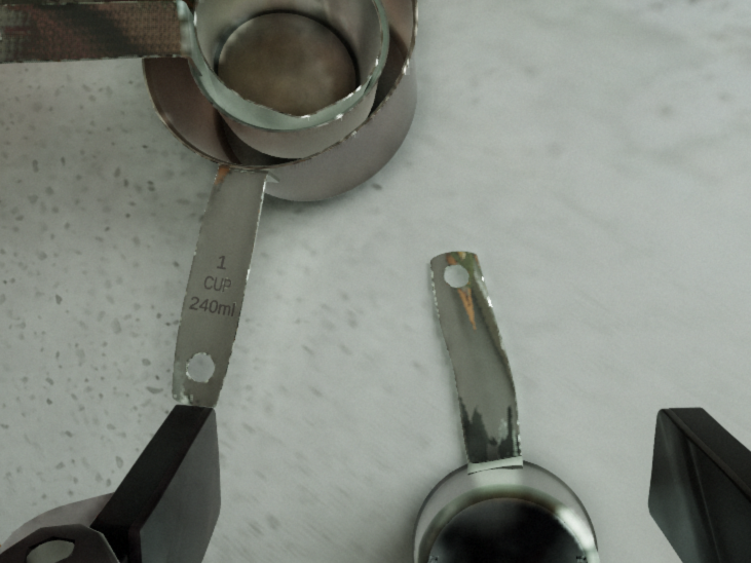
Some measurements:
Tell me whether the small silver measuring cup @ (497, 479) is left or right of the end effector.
right
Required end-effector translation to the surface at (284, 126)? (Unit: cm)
left: 4.1 cm / up: 5.6 cm / forward: 8.7 cm
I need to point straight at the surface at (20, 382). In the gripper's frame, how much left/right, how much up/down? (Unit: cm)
left: 13.9 cm / down: 3.3 cm
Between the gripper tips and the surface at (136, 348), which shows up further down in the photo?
the gripper tips
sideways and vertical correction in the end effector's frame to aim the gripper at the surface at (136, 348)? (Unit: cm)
left: 9.7 cm / down: 2.0 cm
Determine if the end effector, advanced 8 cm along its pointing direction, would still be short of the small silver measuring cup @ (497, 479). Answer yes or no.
no
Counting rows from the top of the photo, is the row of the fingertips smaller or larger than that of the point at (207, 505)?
smaller
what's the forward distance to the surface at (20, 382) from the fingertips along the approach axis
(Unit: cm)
10.0 cm
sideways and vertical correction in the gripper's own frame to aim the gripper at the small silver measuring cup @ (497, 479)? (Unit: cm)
right: 2.1 cm / down: 3.7 cm
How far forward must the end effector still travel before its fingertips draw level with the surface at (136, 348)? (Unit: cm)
10.0 cm
